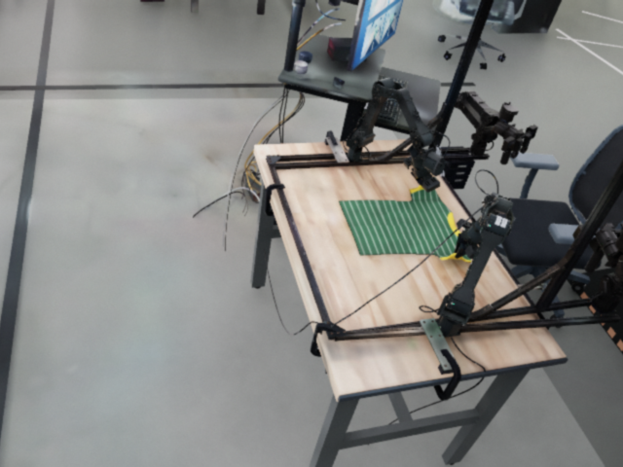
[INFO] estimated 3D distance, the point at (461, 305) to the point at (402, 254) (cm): 38
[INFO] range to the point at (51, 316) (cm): 260
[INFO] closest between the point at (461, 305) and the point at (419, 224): point at (461, 305)
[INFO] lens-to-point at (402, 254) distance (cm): 200
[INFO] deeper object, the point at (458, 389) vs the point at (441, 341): point at (458, 389)
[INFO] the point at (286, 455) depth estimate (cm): 229
